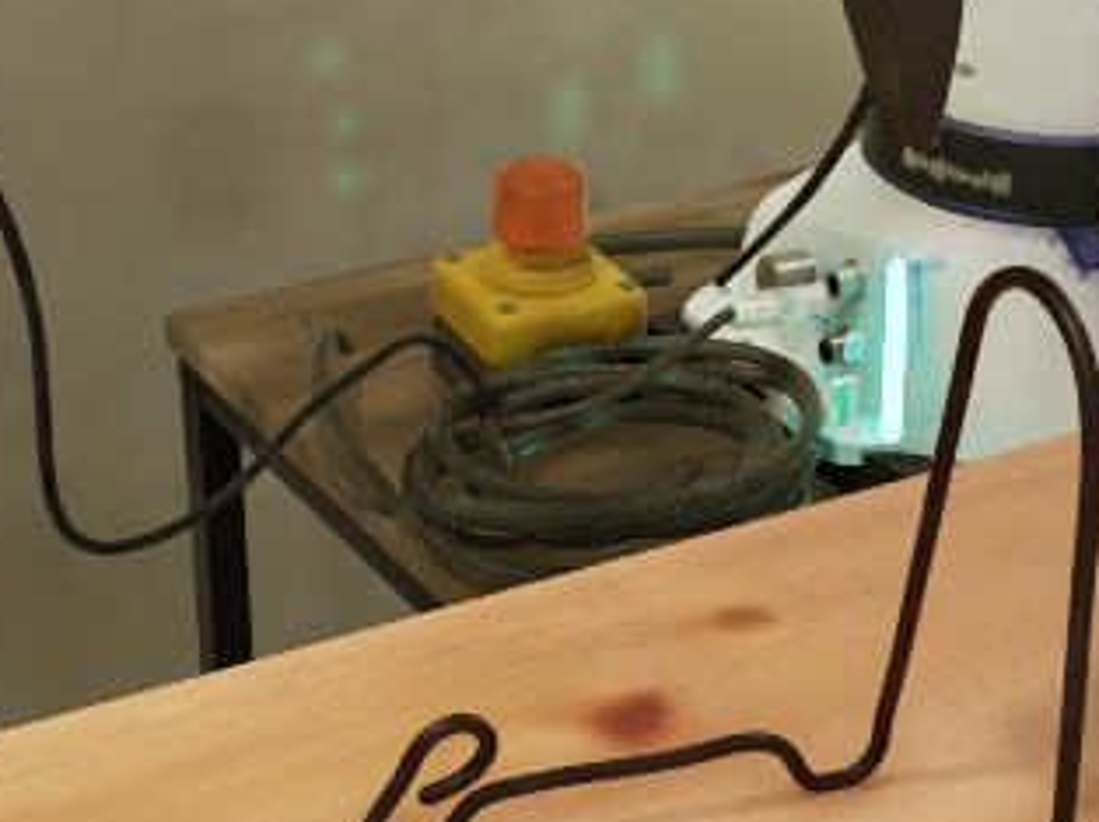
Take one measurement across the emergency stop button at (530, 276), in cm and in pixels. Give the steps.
True size ≈ 8.2 cm
Edge pixels: (504, 164), (548, 352)
Size in pixels = √((548 − 504)² + (352 − 164)²) = 193 px
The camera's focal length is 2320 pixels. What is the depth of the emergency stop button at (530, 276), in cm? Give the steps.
Depth = focal length × true size / size in pixels = 2320 × 8.2 / 193 = 98.6 cm
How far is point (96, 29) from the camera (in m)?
1.190
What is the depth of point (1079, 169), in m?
0.872
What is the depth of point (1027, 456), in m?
0.645
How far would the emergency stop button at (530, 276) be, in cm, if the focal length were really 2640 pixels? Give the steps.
Depth = focal length × true size / size in pixels = 2640 × 8.2 / 193 = 112.2 cm
